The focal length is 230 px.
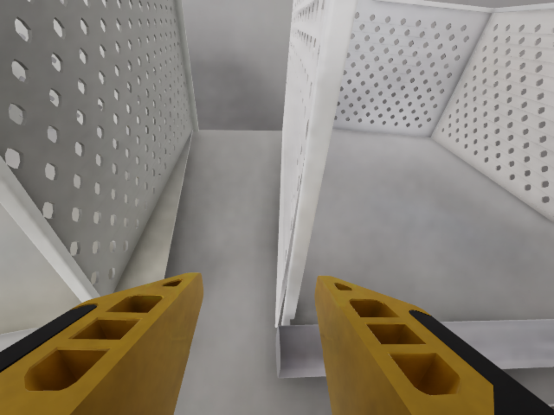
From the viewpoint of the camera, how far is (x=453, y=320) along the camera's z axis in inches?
5.92

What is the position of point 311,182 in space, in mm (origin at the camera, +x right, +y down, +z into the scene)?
(13, -9, 83)

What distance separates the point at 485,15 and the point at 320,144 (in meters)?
0.508

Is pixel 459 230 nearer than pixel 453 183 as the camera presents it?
Yes

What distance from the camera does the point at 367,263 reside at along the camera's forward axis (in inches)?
7.21

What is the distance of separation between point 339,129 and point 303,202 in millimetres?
420

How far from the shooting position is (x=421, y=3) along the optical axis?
1.126ft

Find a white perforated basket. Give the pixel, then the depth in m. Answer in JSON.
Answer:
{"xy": [426, 254], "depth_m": 0.197}

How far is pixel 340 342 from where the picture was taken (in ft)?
0.221

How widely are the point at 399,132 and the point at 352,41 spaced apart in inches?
7.94

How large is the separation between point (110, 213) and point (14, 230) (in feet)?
0.408

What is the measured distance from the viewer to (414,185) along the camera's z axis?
29.6 centimetres

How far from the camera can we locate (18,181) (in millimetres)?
93

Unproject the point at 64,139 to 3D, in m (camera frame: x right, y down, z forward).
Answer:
(-0.110, -0.035, 0.117)

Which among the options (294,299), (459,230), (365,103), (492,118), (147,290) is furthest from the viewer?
(365,103)

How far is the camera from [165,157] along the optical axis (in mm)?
275

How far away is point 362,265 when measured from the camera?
0.180m

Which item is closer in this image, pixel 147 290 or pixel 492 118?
pixel 147 290
